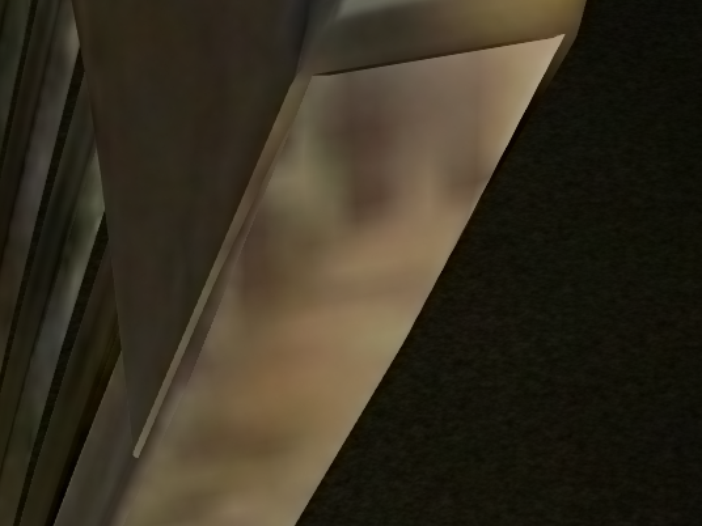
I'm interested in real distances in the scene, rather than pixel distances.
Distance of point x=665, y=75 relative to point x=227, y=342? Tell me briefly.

Around 4.9 feet, point to point.

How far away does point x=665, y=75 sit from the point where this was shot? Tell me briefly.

The camera is 5.4 feet from point x=665, y=75.

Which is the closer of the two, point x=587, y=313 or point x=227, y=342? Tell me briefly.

Should be point x=227, y=342.

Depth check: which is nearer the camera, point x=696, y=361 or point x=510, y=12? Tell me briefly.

That's point x=510, y=12.

